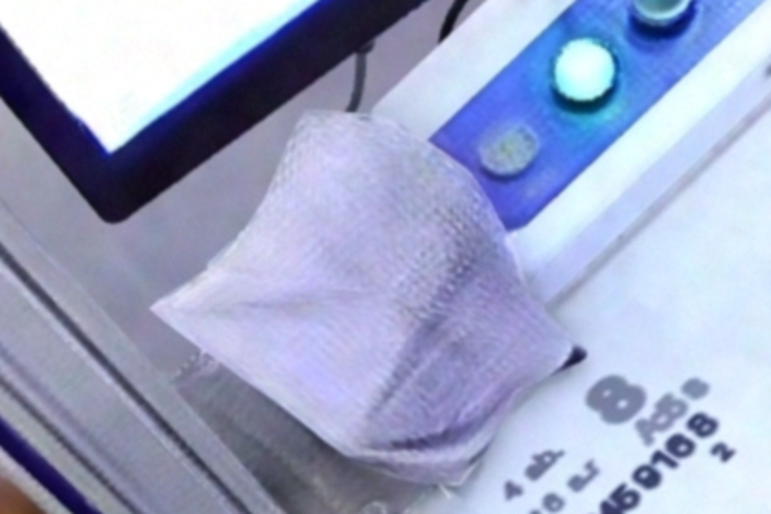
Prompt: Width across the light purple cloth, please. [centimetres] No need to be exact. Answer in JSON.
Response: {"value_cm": 15}

